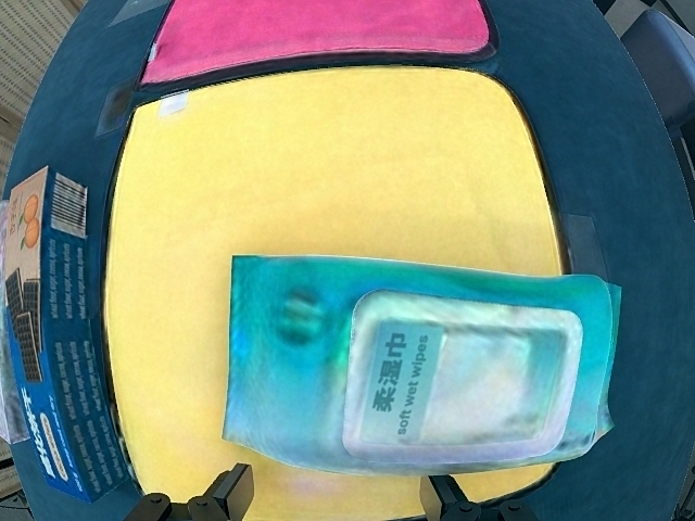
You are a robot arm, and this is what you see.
depth check: pixel [253, 379] vs the teal wet wipes pack at [358, 394], which is farther
Answer:
Pixel [253, 379]
Is pixel [238, 384] at less than 6 centimetres from the camera?
Answer:
No
Distance, the teal wet wipes pack at [358, 394] to pixel [557, 394]?
Answer:
About 8.6 centimetres
closer one? pixel [406, 445] / pixel [529, 50]
Answer:
Pixel [406, 445]
How much distance separates the camera from pixel [557, 394]?
Answer:
About 10.3 centimetres
